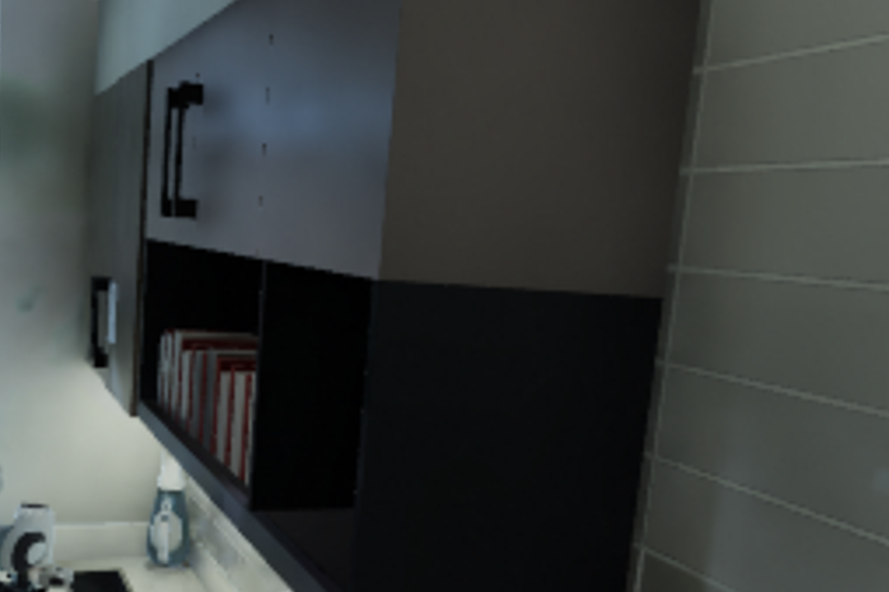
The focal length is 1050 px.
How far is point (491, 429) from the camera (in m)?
1.102
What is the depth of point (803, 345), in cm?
96.0
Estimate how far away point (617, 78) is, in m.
1.083
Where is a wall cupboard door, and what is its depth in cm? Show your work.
Pixel: (134, 145)
Edges: (114, 398), (129, 73)
Apparent size = √((129 − 114)² + (398 − 73)²) = 325 px
Real size ≈ 75.6 cm
Distance from the camera = focal length × real size ÷ apparent size = 1050 × 75.6 ÷ 325 = 244.2 cm
